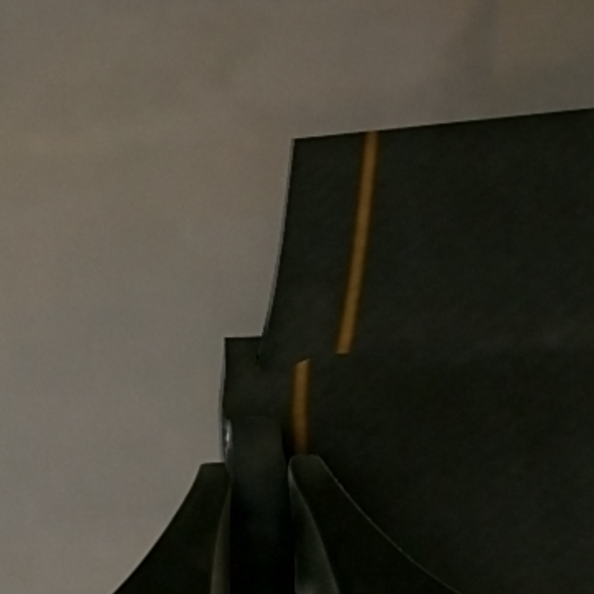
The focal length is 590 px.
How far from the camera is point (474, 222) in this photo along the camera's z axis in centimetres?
11.9

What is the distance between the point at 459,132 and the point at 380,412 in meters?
0.055

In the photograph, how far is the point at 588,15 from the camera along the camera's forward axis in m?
0.212

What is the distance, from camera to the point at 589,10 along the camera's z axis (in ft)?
0.695

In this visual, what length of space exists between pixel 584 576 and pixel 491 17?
17.6 centimetres

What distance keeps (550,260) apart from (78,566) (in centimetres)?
19.9

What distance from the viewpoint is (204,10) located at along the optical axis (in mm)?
227

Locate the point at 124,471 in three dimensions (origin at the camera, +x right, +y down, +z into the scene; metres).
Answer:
(-0.066, 0.067, 0.215)

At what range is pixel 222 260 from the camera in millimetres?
218

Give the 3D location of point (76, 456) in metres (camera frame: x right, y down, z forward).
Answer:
(-0.086, 0.062, 0.217)

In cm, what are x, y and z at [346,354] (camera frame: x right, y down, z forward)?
(0.9, 1.2, 11.7)

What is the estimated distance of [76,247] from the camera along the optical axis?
224mm

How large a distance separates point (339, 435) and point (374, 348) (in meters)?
0.018

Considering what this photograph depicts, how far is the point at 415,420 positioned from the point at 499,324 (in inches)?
0.91

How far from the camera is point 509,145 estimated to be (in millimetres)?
120

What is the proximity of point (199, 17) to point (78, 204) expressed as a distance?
80 millimetres

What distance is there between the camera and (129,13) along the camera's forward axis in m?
0.230

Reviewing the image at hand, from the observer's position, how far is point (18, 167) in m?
0.230
